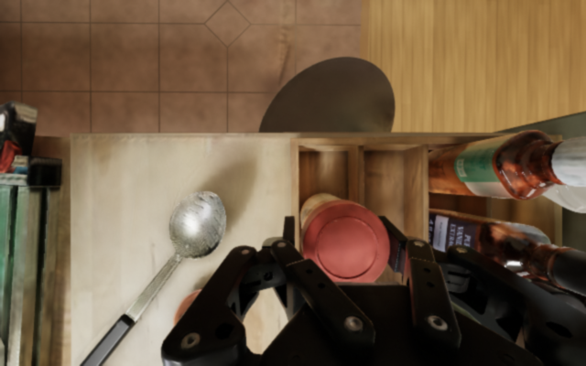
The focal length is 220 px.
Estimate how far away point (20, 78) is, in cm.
116.5
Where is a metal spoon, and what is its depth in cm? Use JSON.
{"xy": [200, 209], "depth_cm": 23.6}
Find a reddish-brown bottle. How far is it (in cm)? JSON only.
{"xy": [531, 152], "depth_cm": 14.1}
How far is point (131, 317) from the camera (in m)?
0.253
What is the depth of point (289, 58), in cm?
117.3
